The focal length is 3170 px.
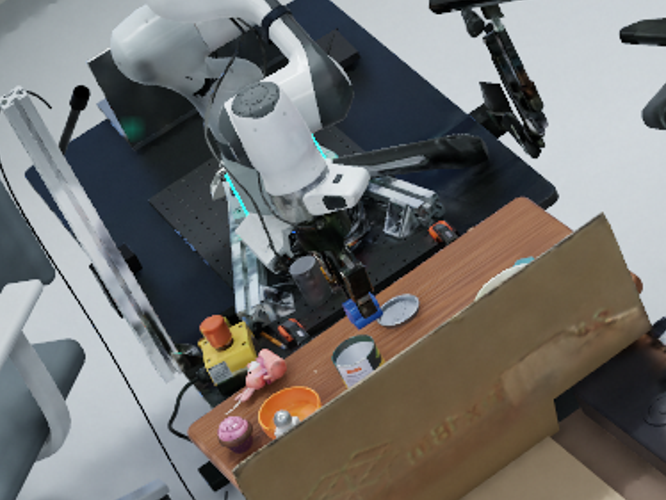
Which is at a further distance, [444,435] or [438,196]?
[438,196]

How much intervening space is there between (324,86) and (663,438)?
64.5 cm

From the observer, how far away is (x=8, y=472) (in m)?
5.139

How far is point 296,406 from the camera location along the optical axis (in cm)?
441.4

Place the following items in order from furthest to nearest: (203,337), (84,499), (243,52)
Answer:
(84,499) → (243,52) → (203,337)

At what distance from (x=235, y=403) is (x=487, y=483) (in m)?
0.407

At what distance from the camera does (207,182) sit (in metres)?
5.102

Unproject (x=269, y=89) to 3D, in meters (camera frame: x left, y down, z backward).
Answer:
(0.082, -0.209, -4.131)

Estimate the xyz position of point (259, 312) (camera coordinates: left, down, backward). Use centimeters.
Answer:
(10.9, 9.2, -469.5)

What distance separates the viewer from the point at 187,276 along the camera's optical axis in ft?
16.149

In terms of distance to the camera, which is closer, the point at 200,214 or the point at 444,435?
the point at 444,435

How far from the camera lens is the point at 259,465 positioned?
161.32 inches

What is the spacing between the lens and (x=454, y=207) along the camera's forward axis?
4.746m

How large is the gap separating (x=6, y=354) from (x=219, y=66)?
0.643m

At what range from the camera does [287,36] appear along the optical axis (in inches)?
166.92

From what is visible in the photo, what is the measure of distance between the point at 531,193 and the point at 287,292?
392 millimetres

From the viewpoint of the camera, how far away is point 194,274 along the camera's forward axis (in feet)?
16.132
